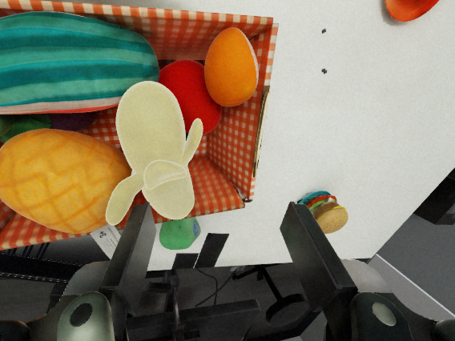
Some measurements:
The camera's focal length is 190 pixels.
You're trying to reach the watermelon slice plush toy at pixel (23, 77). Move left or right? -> Left
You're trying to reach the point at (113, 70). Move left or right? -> Left
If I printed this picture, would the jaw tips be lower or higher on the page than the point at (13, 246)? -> Higher
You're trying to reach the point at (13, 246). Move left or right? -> Left
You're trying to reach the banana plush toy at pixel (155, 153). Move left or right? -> Left
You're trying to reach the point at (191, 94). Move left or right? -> Left
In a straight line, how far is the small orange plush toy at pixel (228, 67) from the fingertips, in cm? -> 10.1 cm
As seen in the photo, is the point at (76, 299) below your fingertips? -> Yes
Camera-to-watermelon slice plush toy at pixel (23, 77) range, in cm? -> 9.8 cm
